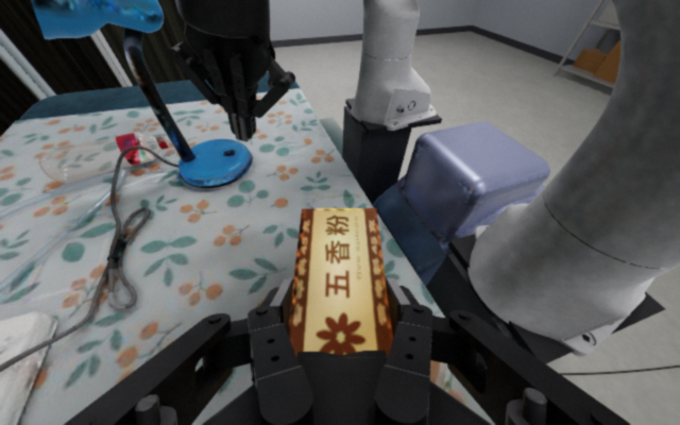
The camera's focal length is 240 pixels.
[request] which one is more distant pixel (342, 215) or the blue desk lamp located at (137, 18)
[reply] The blue desk lamp located at (137, 18).
[request] From this vantage point, how far off is the thin translucent tubing located at (21, 268) (centimetres)?
[reply] About 32.3cm.
[request] How big is the depth gap between pixel (430, 224) and pixel (458, 385) (centimetres)?
[reply] About 31.4cm.
[request] Pixel (446, 271) and pixel (123, 57): which of them is farther from the lens?
[reply] Pixel (123, 57).
